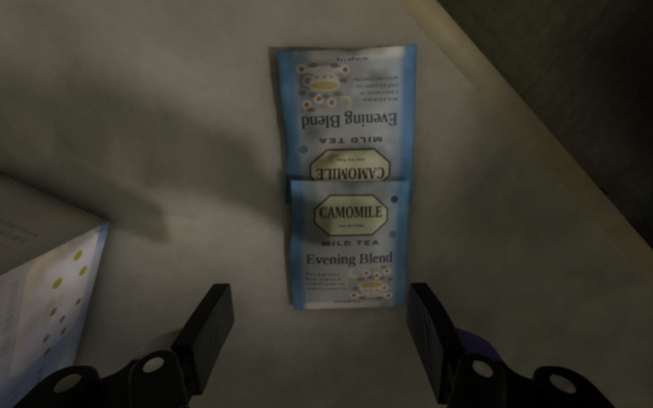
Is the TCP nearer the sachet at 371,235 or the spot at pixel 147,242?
the sachet at 371,235
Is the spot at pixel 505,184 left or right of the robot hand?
right
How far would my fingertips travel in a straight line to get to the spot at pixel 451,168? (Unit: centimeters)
9.4 cm
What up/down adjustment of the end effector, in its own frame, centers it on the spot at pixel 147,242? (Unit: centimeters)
1.2 cm up
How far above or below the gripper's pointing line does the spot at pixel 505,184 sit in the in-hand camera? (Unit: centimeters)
4.5 cm up
